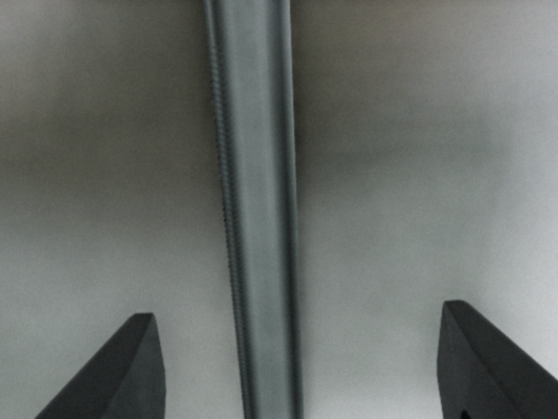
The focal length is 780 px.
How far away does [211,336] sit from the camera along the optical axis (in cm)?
13.9

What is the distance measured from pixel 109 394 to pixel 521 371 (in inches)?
1.74

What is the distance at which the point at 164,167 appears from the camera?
118mm

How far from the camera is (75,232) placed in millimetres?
125

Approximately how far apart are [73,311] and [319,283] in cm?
4.3

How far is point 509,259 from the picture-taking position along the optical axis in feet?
0.424

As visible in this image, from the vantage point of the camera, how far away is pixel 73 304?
13.4 centimetres

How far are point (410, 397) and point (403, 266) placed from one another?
0.107ft

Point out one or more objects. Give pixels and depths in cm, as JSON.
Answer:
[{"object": "dark grey saw blade", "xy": [252, 36], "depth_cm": 10.5}]

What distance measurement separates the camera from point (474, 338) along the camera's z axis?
9.2 centimetres

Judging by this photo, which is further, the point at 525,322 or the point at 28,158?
the point at 525,322

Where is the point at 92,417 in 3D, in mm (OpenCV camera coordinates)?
(-19, 21, 78)

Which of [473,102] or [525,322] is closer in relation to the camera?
[473,102]

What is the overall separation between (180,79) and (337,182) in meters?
0.029

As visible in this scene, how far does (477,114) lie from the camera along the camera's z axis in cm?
11.4

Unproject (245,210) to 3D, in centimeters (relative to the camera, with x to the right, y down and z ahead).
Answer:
(-0.5, 0.0, 12.1)

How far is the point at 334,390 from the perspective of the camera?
147 millimetres
